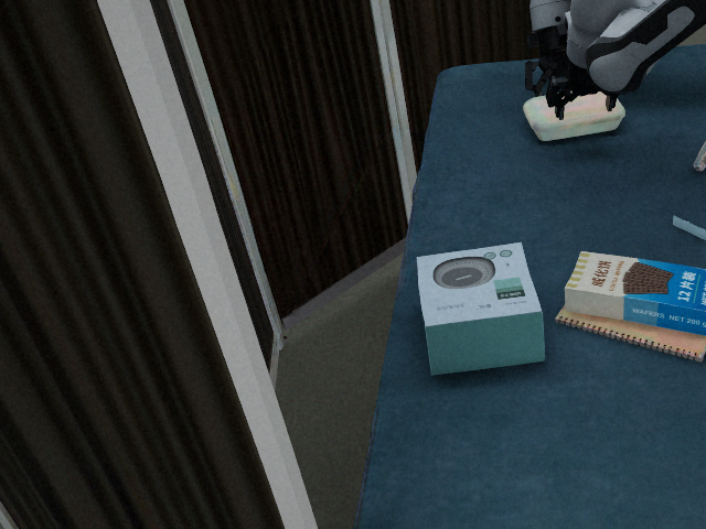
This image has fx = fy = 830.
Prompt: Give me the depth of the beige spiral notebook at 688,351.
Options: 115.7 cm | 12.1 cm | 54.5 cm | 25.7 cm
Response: 115.7 cm

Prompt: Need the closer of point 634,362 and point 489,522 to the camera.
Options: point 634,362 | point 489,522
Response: point 489,522

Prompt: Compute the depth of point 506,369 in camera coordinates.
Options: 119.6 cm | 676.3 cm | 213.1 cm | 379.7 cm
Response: 119.6 cm

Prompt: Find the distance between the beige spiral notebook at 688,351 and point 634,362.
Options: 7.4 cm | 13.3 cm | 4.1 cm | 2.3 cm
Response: 7.4 cm

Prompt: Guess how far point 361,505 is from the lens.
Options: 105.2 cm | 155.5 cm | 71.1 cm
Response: 105.2 cm

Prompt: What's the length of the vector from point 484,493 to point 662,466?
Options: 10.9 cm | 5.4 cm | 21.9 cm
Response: 21.9 cm

